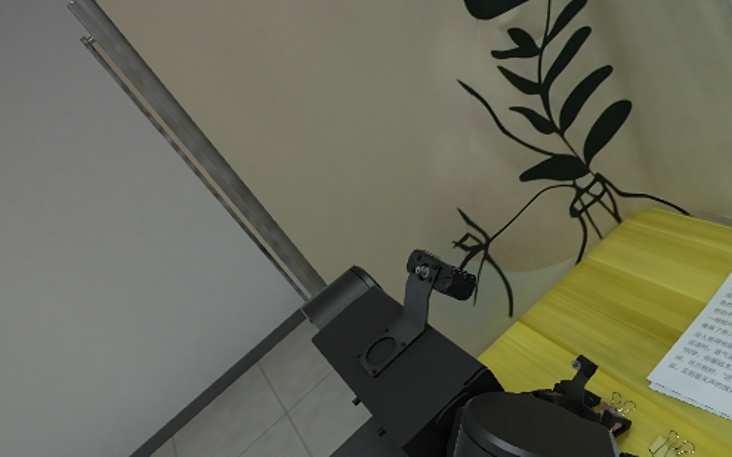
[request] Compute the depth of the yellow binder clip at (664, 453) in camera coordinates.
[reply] 0.879 m
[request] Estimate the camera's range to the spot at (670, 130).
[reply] 1.123 m
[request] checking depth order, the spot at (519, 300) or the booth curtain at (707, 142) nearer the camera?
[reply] the booth curtain at (707, 142)
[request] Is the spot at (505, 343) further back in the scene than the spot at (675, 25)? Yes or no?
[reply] yes
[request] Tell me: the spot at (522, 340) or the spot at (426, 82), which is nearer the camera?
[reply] the spot at (426, 82)
